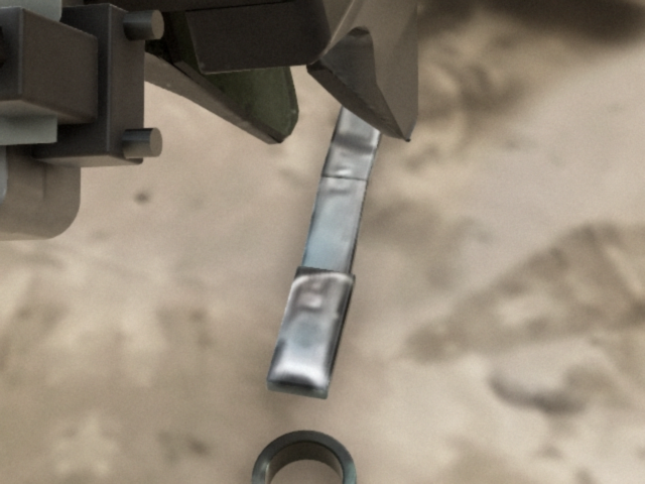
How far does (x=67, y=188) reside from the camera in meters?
0.27

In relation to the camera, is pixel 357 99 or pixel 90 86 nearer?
pixel 90 86

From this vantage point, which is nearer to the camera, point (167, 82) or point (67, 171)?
point (67, 171)

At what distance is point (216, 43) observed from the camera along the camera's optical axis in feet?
0.98

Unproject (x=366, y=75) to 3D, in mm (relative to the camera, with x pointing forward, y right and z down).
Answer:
(365, 9, -33)

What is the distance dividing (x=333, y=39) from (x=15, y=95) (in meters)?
0.08

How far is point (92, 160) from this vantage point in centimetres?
26.1

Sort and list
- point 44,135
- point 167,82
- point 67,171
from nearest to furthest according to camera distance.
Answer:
point 44,135, point 67,171, point 167,82

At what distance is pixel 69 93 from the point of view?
9.80 inches

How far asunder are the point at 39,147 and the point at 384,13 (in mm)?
110

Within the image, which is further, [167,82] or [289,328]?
[289,328]

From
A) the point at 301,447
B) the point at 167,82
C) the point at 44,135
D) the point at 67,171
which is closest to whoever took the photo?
the point at 44,135

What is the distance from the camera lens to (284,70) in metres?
0.42

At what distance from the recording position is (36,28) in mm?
241

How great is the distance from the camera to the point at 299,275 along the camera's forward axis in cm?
41.4

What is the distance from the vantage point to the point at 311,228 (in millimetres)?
431

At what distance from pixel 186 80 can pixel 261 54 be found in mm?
78

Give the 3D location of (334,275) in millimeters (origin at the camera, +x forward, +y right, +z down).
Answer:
(414, 3, 8)

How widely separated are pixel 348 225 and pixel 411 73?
45 mm

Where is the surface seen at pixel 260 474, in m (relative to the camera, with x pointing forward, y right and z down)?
(0.393, -0.013, 0.049)

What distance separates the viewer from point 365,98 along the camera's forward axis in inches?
14.95
